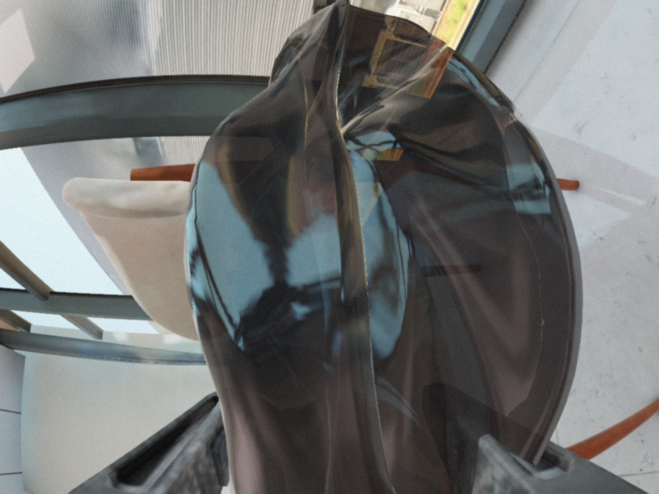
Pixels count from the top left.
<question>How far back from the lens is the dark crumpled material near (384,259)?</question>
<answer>6.8 centimetres.</answer>
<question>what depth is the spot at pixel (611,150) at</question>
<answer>40.7 centimetres.</answer>
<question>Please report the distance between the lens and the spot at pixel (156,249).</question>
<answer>48.5 centimetres.</answer>
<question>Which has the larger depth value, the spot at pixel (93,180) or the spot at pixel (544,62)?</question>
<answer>The spot at pixel (544,62).</answer>
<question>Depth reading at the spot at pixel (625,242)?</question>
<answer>39.1 centimetres.</answer>
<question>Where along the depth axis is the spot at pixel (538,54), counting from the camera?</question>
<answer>53.5 centimetres.</answer>
